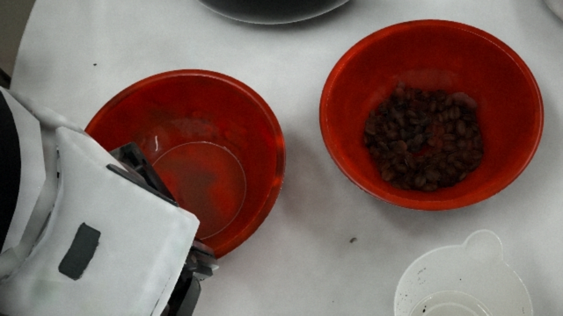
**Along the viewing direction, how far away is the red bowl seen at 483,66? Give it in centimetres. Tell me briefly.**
I'd estimate 54.1 centimeters.

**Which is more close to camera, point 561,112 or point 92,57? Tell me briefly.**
Point 561,112 is the nearer one.

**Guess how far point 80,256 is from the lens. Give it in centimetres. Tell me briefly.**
Approximately 25.6 centimeters.

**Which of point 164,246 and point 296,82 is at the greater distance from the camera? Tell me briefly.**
Point 296,82 sits farther back.

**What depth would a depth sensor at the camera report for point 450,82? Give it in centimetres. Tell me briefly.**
I'd estimate 56.3 centimeters.

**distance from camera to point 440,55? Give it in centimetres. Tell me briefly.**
I'd say 55.6 centimeters.

